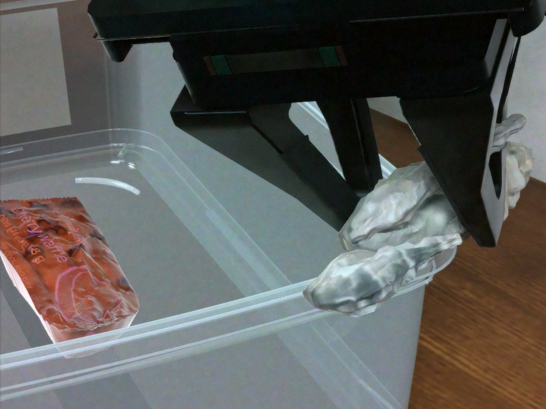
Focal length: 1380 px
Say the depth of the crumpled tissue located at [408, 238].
~35.1 cm

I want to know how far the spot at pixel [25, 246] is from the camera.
~56.4 cm

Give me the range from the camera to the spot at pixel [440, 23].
~28.5 cm

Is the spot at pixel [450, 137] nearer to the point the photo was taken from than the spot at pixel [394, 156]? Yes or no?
yes

